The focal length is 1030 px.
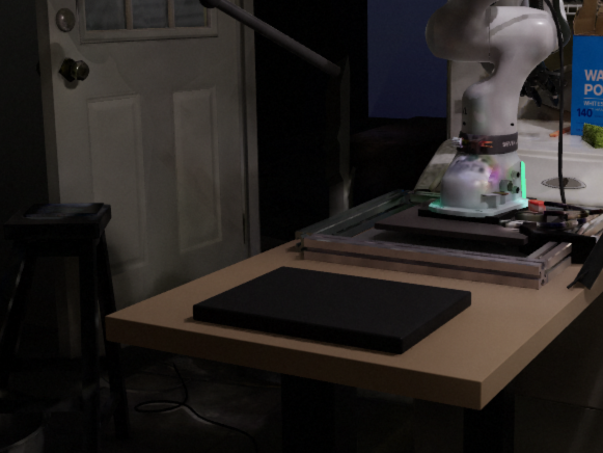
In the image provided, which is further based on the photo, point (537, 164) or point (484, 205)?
point (537, 164)

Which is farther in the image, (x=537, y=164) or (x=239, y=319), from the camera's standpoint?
(x=537, y=164)

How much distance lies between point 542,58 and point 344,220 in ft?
1.625

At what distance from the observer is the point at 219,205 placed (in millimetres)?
3519

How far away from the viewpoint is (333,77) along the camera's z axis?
2.155m

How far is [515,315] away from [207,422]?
6.100ft

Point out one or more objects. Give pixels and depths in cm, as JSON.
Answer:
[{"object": "black stool", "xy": [27, 235], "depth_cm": 268.3}]

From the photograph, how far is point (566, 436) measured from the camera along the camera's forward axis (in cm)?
220.1

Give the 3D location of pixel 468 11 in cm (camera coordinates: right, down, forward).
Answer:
(31.3, -40.3, 190.6)

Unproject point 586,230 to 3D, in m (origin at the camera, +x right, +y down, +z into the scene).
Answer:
(0.519, 0.008, 1.840)

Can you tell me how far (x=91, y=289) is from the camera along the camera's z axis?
8.905 feet

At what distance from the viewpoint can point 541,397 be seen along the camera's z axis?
2213 millimetres

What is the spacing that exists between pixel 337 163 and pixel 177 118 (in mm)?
1243

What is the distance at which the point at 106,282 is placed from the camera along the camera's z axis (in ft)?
9.612

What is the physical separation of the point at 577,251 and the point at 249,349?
2.098 feet

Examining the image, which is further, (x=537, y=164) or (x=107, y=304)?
(x=107, y=304)

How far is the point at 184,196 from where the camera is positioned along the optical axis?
3366mm

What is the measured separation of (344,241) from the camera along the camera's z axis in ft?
5.941
